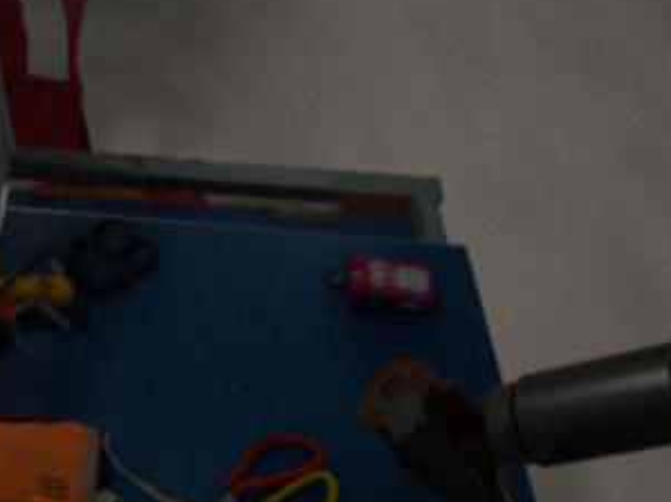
### From the viewpoint of this shot, is the magenta rectangular box located at column 389, row 285 under 2400 mm away?
Yes.

### Calculate the distance from the spot at column 75, row 243 to the magenta rectangular box located at column 389, row 285.
369 mm.

### How far is the spot at column 366, row 305 located from the spot at column 72, row 93?
956 mm.

